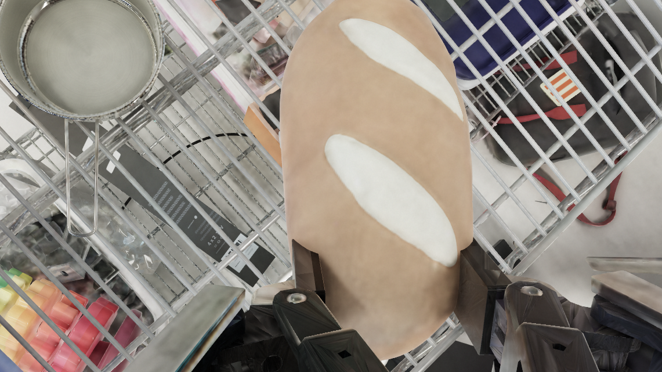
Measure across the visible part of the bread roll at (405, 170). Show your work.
Actual size ≈ 5.9 cm
Edges: (283, 178), (472, 166)
Size in the image = √((472 − 283)² + (178 − 166)²) = 189 px
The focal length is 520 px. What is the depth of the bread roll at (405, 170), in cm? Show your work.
Depth = focal length × actual size ÷ size in the image = 520 × 5.9 ÷ 189 = 16.2 cm
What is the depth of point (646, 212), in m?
1.215
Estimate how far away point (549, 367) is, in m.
0.092
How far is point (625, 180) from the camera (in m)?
1.209
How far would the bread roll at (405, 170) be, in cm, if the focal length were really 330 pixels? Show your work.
Depth = focal length × actual size ÷ size in the image = 330 × 5.9 ÷ 189 = 10.3 cm
